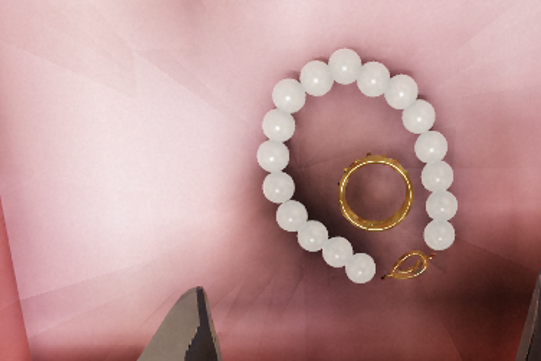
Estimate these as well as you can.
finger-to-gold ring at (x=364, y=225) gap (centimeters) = 4.5
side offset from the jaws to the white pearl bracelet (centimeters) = left 2.4
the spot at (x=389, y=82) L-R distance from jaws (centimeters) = right 0.8
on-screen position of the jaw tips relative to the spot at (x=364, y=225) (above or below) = below
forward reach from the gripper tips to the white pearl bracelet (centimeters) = 4.8
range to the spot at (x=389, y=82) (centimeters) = 16.4
